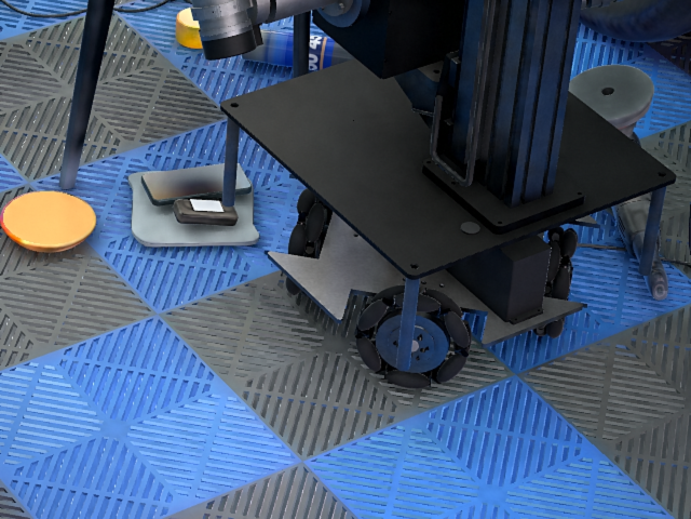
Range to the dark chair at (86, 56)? Around 4.36m
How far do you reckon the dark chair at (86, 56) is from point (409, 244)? Around 0.75m
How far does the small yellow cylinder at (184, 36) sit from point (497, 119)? Around 1.07m
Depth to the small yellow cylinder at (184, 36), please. Around 4.84m
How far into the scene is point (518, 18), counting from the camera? Around 3.80m
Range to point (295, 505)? Around 3.93m
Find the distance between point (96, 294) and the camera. Around 4.28m
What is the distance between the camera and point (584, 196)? Around 4.00m
